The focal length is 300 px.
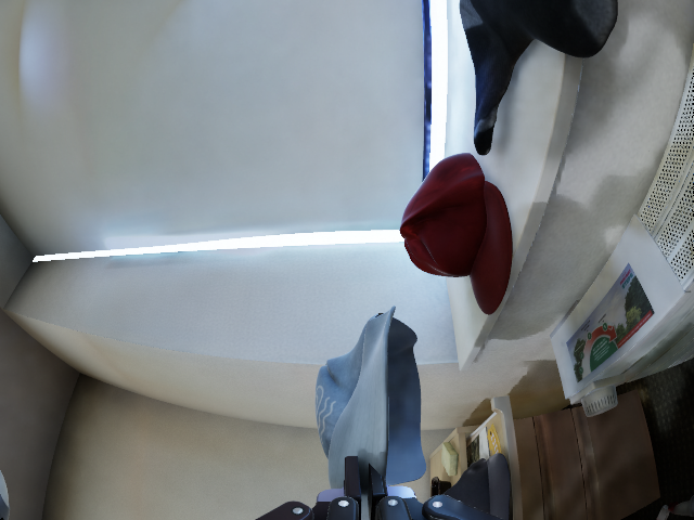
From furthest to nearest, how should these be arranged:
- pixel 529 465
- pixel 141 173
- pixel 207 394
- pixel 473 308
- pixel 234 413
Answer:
pixel 234 413 > pixel 207 394 > pixel 141 173 > pixel 529 465 > pixel 473 308

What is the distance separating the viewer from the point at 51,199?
2.488 ft

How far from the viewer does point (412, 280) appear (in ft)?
2.327

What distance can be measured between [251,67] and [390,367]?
1.981ft

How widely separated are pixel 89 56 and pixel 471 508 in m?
0.970

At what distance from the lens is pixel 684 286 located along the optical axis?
15.8cm

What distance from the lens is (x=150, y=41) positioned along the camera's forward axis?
1.396ft

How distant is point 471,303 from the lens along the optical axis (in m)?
0.474

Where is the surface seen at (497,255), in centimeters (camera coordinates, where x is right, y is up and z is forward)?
(18.0, 0.6, 32.8)

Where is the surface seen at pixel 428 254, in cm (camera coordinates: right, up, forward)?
(12.4, 0.9, 44.2)

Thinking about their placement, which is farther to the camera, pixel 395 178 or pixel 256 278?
pixel 256 278

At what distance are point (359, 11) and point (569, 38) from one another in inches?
17.59

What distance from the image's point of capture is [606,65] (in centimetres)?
14.5

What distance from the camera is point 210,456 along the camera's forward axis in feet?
3.601

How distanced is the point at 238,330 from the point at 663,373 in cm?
129.4

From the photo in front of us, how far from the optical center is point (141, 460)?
3.449ft

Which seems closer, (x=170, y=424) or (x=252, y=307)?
(x=252, y=307)
